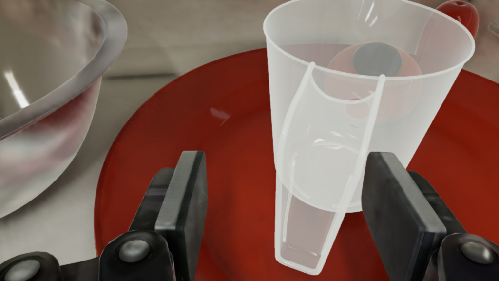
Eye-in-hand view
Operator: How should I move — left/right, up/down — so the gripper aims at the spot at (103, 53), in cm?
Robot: left: 7.6 cm, up: 2.5 cm
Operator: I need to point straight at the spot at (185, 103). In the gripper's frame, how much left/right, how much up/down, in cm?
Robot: left: 5.1 cm, down: 1.8 cm
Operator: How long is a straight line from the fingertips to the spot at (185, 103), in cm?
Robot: 12.4 cm
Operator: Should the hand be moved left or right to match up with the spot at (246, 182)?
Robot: left
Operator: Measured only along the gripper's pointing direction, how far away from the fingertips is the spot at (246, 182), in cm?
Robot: 6.7 cm
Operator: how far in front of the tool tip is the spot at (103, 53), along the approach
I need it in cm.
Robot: 6.0 cm
